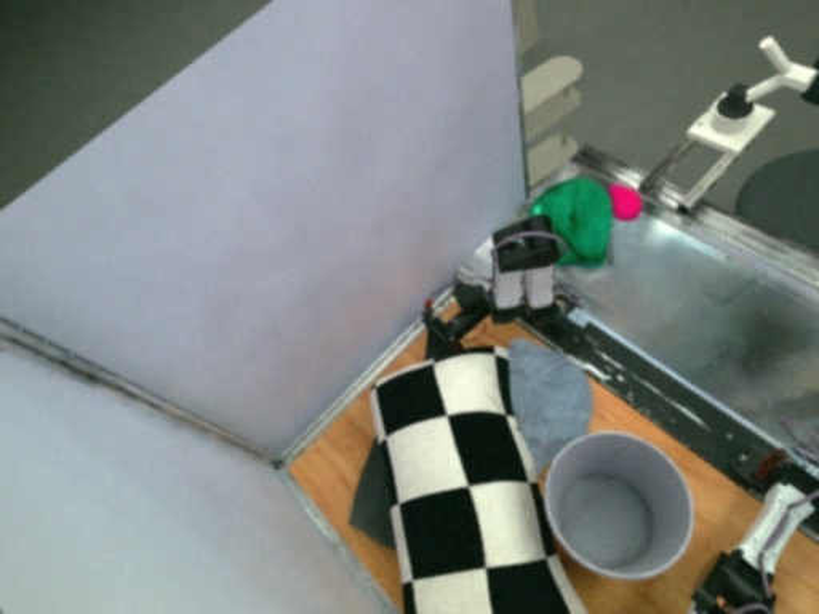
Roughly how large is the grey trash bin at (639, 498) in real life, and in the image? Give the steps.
Actual span ≈ 24.9 cm
Edges: (543, 506), (693, 506)
Span in the image = 693 - 543 = 150 px
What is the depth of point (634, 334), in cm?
131.8
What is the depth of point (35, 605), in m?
0.427
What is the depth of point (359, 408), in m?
1.404
